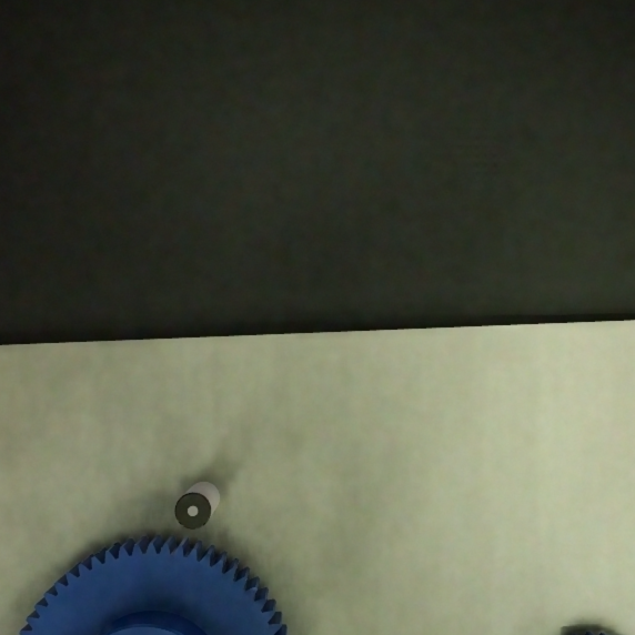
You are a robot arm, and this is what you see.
So is the surface at (x=496, y=53) further from the camera than 400 mm, would you say? Yes or no? Answer: No.
How far back from the lens is the surface at (x=475, y=280)? Answer: 205 mm.
What's the range from the camera to the surface at (x=360, y=412)? Answer: 196 mm.
What's the z-distance of the surface at (x=525, y=266) from the camera? Answer: 206 mm.
What's the camera depth reading for the surface at (x=537, y=338)? Answer: 198 mm.
Estimate the distance that separates the surface at (x=525, y=266) and the surface at (x=537, y=338). Answer: 19 mm.
Determine whether the surface at (x=325, y=597) is positioned at a distance of less than 80 mm from the camera. Yes or no? Answer: No.
